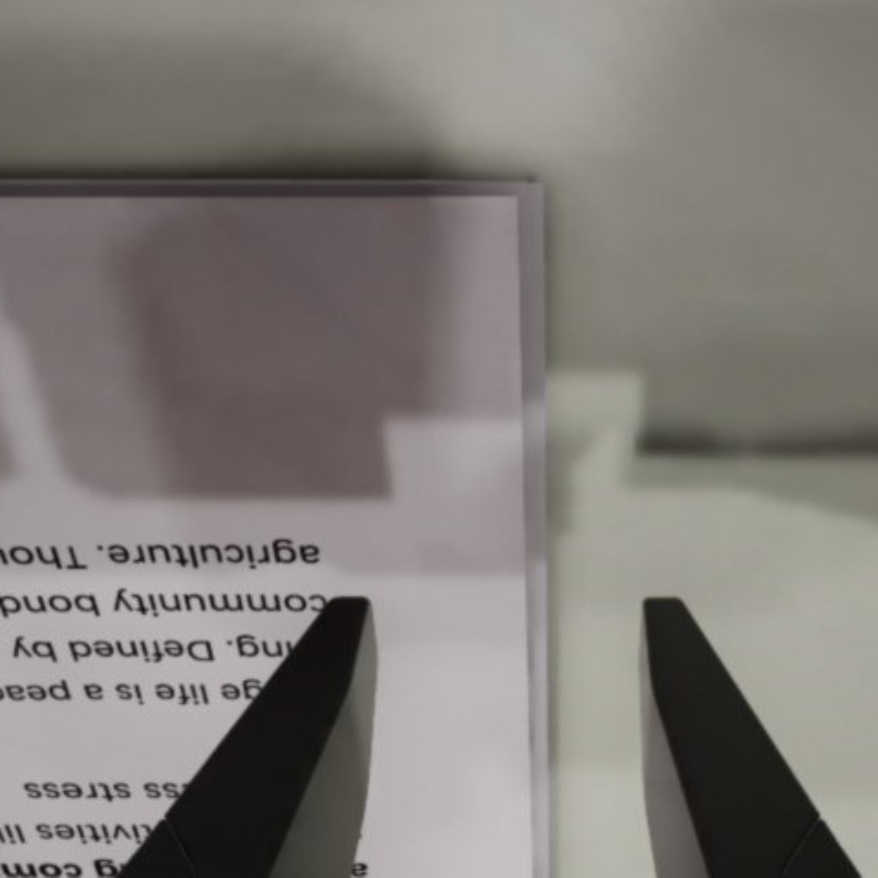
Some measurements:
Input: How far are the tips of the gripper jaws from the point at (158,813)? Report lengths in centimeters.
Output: 8.0 centimeters
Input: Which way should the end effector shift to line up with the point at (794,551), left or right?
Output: right
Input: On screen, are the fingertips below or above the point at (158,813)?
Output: above
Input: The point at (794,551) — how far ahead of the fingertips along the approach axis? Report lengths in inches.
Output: 0.9 inches
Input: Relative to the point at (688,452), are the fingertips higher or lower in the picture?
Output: lower
